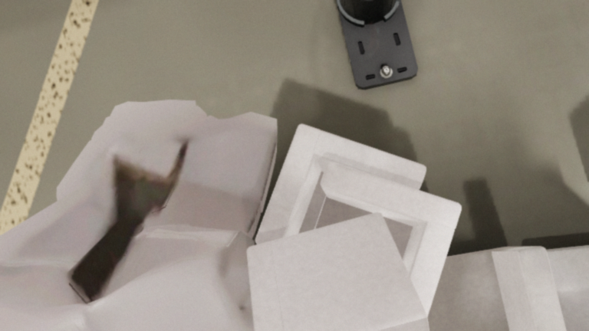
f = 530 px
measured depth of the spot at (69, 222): 0.519 metres.
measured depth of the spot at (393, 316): 0.357 metres.
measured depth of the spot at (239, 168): 0.545 metres.
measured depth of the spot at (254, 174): 0.542 metres.
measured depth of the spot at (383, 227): 0.426 metres.
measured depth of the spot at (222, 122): 0.558 metres.
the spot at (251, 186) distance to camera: 0.539 metres.
